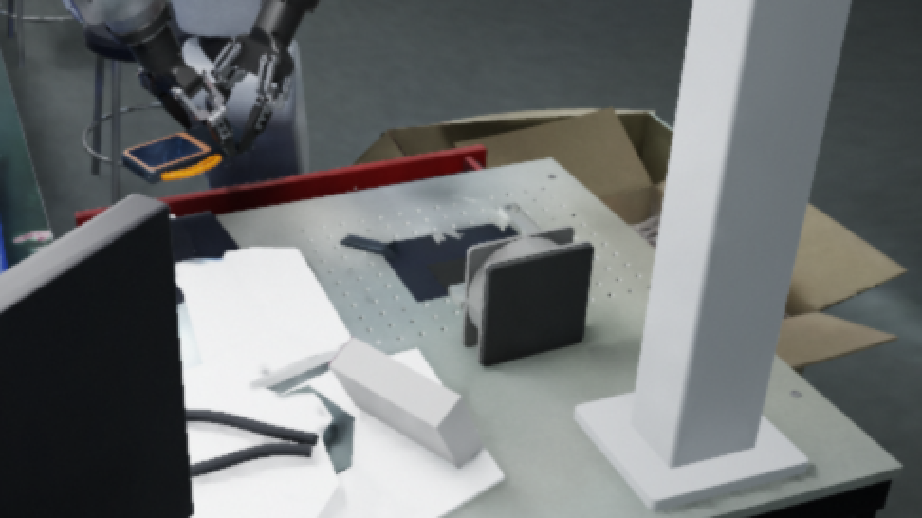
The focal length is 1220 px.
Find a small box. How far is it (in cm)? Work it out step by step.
Location: (433, 424)
Edges: (334, 357), (482, 445)
Span in the image = sqrt((482 - 334)^2 + (445 - 357)^2) = 172 px
True span ≈ 15.6 cm
Distance from the camera = focal length * true span / span in the image = 1220 * 15.6 / 172 = 110.7 cm
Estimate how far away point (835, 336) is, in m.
1.570
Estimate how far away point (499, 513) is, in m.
1.054
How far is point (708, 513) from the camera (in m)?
1.049
